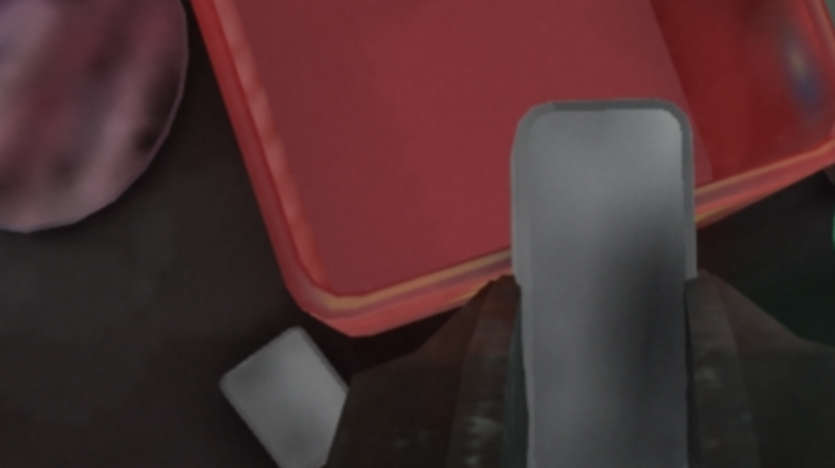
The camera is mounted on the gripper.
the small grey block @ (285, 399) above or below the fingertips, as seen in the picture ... Below.
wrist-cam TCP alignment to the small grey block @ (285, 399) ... Left 0.051 metres / down 0.045 metres.
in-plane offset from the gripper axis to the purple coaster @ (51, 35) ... Left 0.098 metres / up 0.007 metres.
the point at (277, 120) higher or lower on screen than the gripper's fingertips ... Higher.
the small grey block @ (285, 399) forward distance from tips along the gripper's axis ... 0.053 metres.
